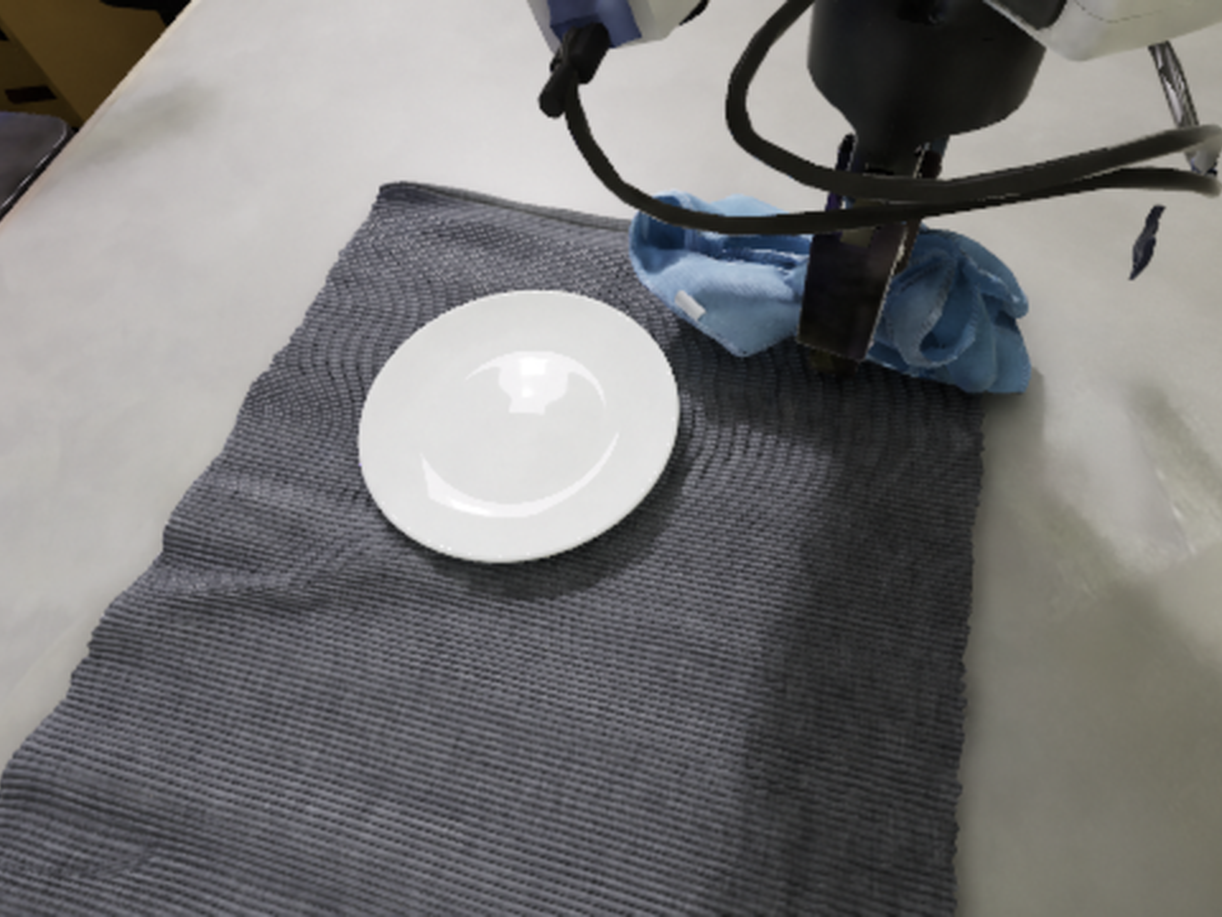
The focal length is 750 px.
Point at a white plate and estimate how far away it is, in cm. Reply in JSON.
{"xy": [566, 457], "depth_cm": 32.3}
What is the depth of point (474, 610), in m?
0.30
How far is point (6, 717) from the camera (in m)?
0.29
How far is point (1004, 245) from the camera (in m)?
0.39
